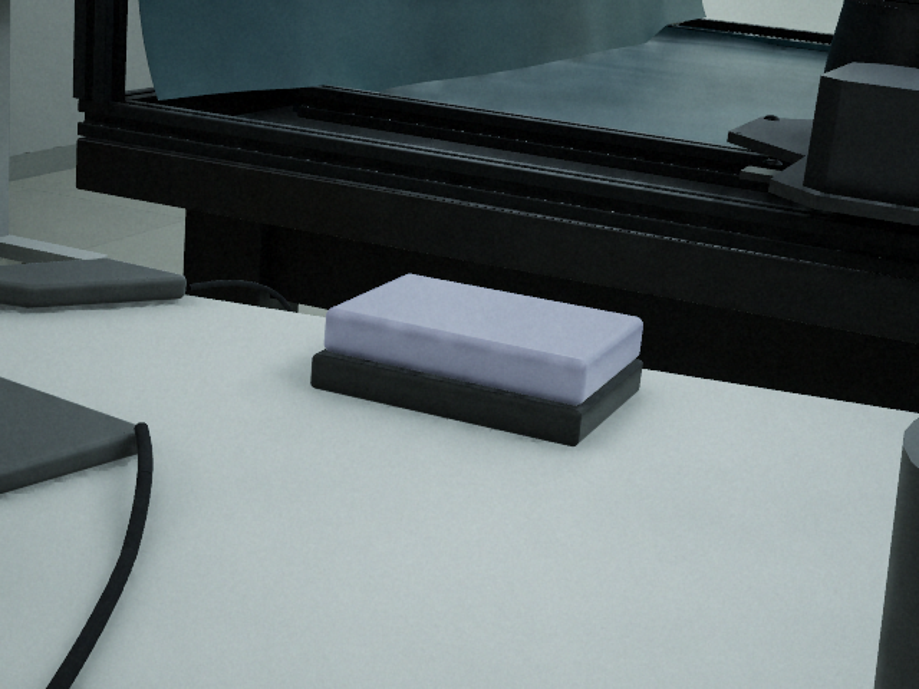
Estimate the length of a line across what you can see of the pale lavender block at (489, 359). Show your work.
Physical size ~ 10.7 cm
Edge pixels: (324, 328), (638, 388)
Apparent size = sqrt((638 - 324)**2 + (388 - 328)**2) = 320 px
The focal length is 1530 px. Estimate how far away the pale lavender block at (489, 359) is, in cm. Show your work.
Distance from the camera = focal length * physical size / apparent size = 1530 * 10.7 / 320 = 51.2 cm
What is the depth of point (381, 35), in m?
1.054
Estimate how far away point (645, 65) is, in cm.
140.8
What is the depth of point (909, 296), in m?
0.666
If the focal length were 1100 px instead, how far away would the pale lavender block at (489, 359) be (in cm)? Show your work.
Distance from the camera = focal length * physical size / apparent size = 1100 * 10.7 / 320 = 36.8 cm
